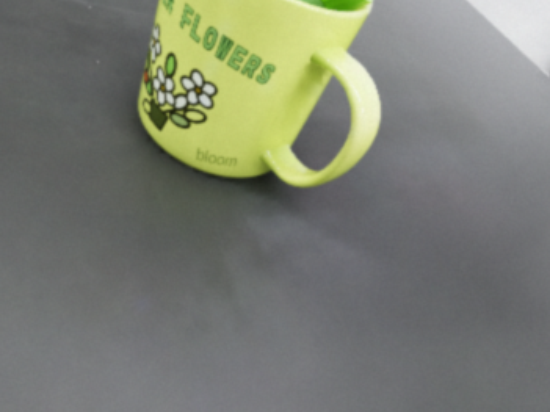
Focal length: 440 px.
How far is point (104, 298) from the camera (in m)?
0.157
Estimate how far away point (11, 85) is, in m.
0.199
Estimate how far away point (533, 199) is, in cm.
35.7
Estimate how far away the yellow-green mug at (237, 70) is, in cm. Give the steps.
Physical size ≈ 9.9 cm
Edges: (144, 70), (365, 70)
Apparent size = 365 − 144 = 221 px
Depth = focal length × physical size / apparent size = 440 × 9.9 / 221 = 19.7 cm
